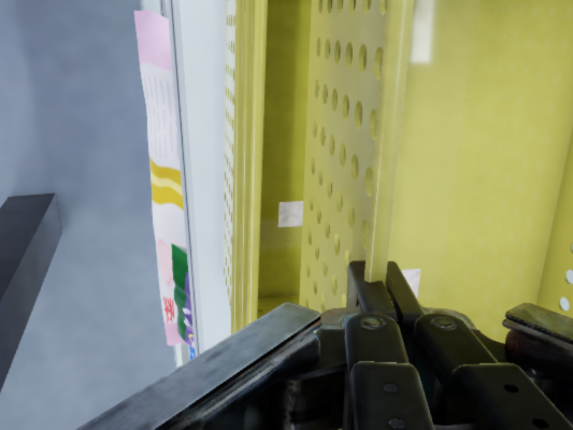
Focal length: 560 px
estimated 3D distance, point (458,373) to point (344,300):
9.3 cm
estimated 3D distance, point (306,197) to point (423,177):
6.1 cm
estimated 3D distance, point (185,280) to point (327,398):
55.9 cm
